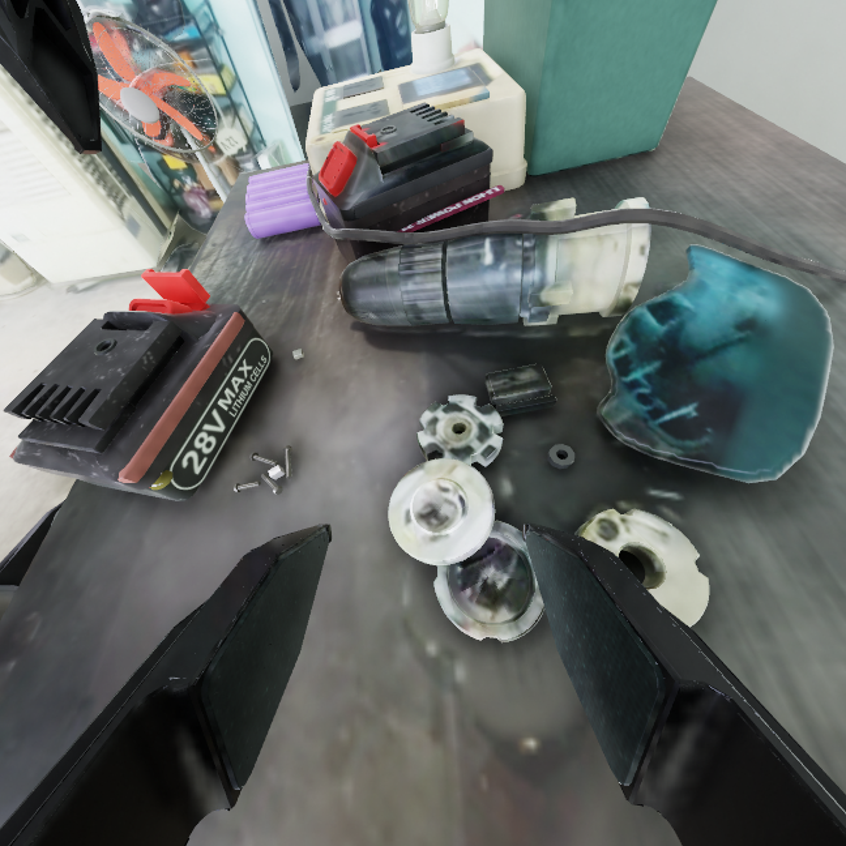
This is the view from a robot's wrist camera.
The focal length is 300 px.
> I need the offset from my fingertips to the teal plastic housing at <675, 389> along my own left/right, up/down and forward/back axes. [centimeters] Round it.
10 right, 4 up and 5 forward
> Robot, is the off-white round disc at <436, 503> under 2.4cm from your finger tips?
no
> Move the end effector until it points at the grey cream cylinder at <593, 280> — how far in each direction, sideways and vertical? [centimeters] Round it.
8 right and 8 up
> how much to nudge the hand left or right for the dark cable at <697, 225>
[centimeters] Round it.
11 right
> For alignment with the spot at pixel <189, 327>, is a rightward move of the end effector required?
no
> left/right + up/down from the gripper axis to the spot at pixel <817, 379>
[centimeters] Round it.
14 right and 4 up
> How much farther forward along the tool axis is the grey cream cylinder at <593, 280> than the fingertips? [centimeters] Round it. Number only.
8
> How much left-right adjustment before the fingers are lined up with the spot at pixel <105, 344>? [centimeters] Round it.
15 left
